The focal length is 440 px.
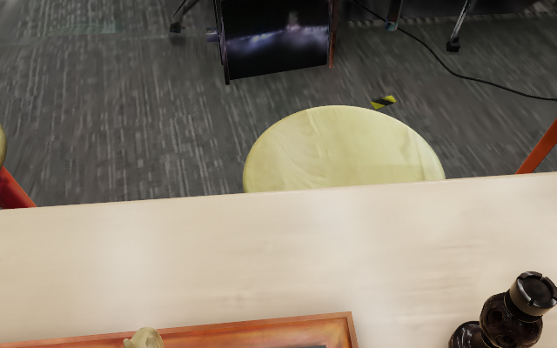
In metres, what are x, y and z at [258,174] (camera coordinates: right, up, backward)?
(-0.034, -0.001, -0.727)

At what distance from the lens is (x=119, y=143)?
5.634 ft

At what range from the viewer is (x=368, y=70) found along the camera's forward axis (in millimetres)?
1986

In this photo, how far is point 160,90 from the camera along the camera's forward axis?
191.7 centimetres

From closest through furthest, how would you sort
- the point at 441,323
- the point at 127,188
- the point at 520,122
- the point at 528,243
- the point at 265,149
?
1. the point at 441,323
2. the point at 528,243
3. the point at 265,149
4. the point at 127,188
5. the point at 520,122

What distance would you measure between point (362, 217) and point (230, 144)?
4.729 ft

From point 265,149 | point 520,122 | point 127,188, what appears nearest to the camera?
point 265,149

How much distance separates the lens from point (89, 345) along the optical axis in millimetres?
226

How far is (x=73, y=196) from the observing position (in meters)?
1.555

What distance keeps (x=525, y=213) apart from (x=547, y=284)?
0.128m

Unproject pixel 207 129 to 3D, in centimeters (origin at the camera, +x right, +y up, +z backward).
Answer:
(-28.4, 17.9, -176.5)

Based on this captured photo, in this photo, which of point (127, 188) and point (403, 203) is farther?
point (127, 188)

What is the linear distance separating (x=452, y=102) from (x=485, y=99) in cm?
14.0

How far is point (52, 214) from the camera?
299 millimetres

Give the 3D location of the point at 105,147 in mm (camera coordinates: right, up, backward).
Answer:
(-668, 103, -1706)

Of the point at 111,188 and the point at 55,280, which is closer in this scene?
the point at 55,280

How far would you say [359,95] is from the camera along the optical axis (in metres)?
1.888

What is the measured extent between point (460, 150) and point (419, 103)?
0.942 feet

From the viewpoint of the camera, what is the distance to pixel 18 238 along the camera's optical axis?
0.942 feet

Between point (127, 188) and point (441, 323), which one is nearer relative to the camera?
point (441, 323)

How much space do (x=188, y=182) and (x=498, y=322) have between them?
1458mm

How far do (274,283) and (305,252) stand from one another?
0.028 m

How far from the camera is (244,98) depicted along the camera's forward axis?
1.880 meters
